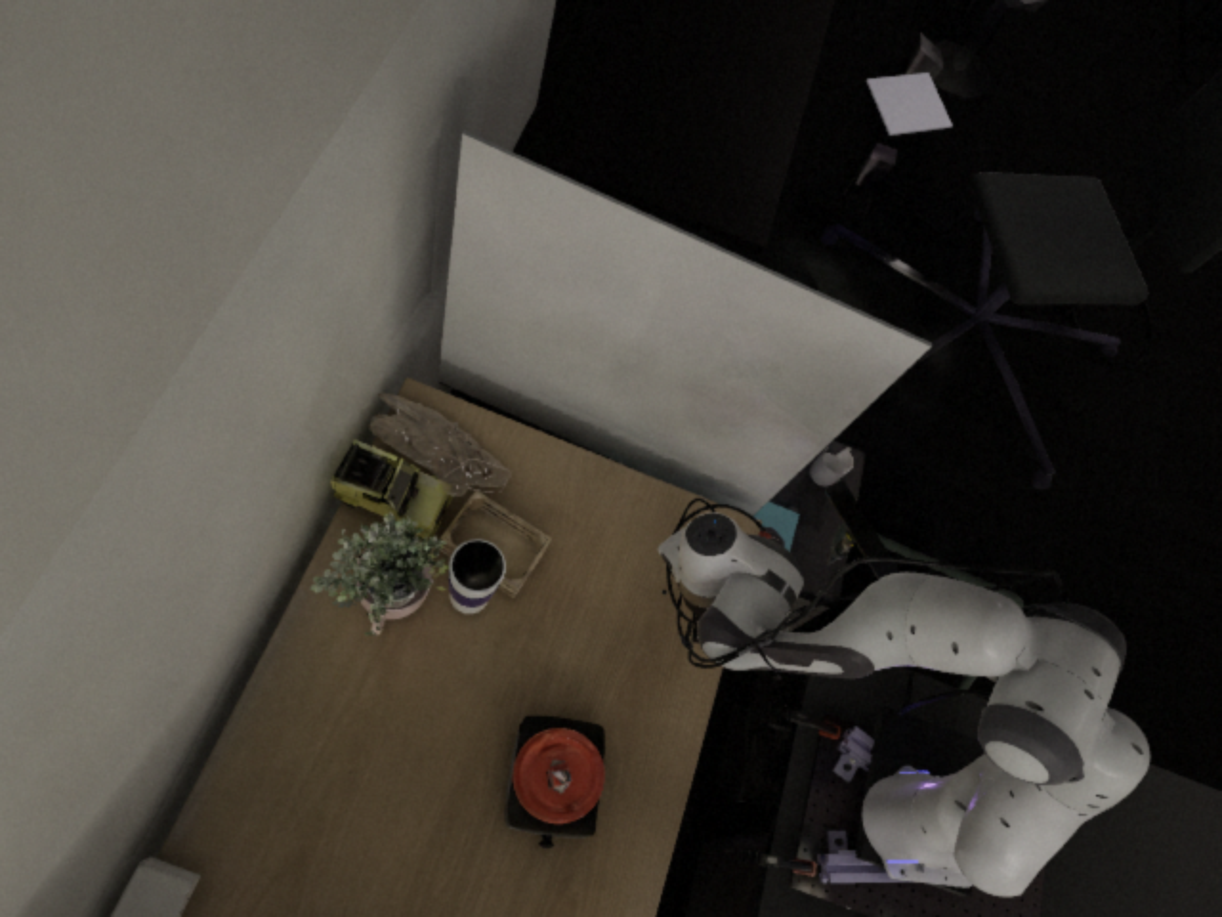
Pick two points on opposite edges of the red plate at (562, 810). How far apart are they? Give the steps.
Real size ~ 13.9 cm
Edge pixels: (559, 728), (559, 823)
Size in the image = 823 - 728 = 95 px
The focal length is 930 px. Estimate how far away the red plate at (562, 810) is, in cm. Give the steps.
Depth = focal length * real size / size in the image = 930 * 13.9 / 95 = 136.1 cm
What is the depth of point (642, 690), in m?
1.604
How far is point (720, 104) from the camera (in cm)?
231.6
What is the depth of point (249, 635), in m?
1.493
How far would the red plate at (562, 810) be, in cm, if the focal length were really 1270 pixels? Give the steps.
Depth = focal length * real size / size in the image = 1270 * 13.9 / 95 = 185.8 cm
